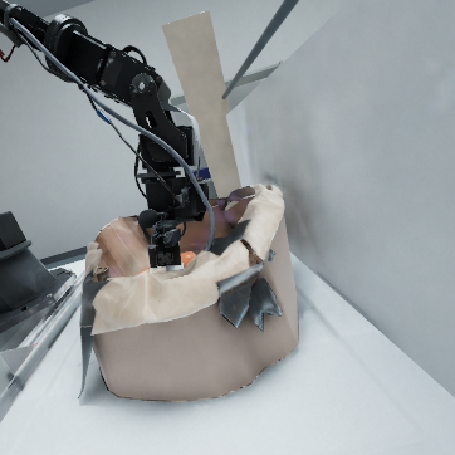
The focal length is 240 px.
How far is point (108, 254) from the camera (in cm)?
31.7
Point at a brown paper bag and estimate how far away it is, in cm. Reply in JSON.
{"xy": [224, 341], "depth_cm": 15.7}
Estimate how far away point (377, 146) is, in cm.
12.8
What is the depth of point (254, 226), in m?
0.178
